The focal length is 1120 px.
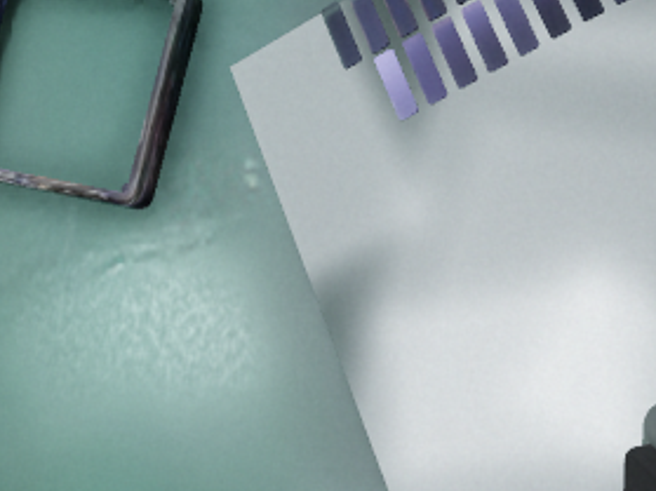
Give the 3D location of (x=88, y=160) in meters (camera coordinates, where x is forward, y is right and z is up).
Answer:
(0.263, -0.056, 0.020)

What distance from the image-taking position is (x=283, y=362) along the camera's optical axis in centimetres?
23.3

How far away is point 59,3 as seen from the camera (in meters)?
0.275

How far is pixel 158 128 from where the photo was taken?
25.0 cm

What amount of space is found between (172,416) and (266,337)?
1.10 inches

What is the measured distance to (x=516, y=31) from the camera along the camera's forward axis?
0.225m

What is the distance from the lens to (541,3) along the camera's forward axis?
224 millimetres

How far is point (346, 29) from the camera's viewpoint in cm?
24.0

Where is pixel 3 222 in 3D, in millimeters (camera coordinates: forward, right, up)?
(269, -79, 6)

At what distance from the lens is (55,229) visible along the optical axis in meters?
0.263

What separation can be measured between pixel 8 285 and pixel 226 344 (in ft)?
0.202

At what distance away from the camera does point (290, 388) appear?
9.11 inches

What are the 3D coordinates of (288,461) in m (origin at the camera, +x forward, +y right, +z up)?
(0.228, -0.008, -0.044)

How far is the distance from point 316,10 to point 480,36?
39 millimetres

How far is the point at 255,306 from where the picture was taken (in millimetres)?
238

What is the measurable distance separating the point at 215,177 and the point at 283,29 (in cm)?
3.5
